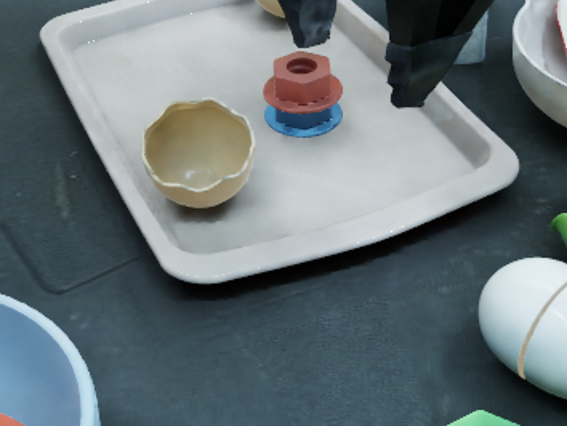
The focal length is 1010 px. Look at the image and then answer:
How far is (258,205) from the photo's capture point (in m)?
0.397

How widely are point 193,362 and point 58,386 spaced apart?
0.060 metres

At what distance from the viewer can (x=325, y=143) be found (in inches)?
16.82

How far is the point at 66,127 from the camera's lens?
1.484ft

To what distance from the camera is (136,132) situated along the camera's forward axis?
0.441 meters

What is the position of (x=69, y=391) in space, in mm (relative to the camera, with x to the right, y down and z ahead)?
(-59, 49, 281)

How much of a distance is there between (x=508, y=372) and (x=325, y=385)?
0.060 m

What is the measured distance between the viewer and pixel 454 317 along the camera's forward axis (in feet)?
1.142

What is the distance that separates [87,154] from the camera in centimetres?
43.5

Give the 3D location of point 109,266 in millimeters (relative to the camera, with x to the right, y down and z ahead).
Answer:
(-64, 20, 378)

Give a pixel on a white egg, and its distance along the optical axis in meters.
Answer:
[503, 303], 0.307 meters

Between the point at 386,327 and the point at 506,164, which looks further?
the point at 506,164

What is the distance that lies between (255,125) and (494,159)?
0.346 ft

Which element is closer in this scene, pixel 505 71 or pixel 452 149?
pixel 452 149

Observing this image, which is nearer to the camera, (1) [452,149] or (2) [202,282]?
(2) [202,282]

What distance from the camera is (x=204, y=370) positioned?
33.5 cm

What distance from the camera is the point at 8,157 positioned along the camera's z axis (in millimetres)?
436

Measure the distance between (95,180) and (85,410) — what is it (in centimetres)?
18.1
